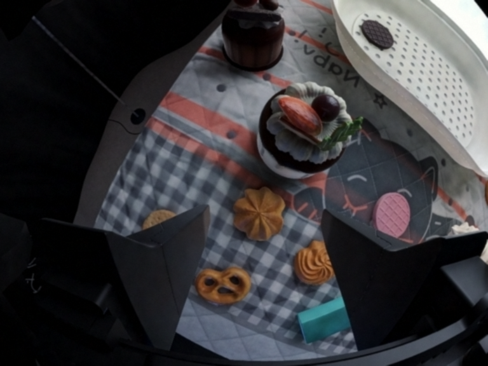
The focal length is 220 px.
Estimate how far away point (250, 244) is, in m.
0.179
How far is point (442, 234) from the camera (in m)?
0.172
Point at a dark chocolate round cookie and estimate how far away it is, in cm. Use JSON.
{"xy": [371, 33], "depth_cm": 17.9}
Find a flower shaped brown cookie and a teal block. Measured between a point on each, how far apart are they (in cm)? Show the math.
Flower shaped brown cookie: pixel (265, 218), depth ≈ 16.6 cm
Teal block: pixel (324, 318), depth ≈ 15.5 cm
Difference across the image ≈ 10.5 cm
Depth difference = 16.6 - 15.5 = 1.1 cm
Total distance = sqrt(difference across the image^2 + depth difference^2) = sqrt(10.5^2 + 1.1^2) = 10.6 cm
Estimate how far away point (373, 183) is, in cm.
17.9
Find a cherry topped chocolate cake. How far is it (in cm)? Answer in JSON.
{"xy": [250, 37], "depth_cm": 14.5}
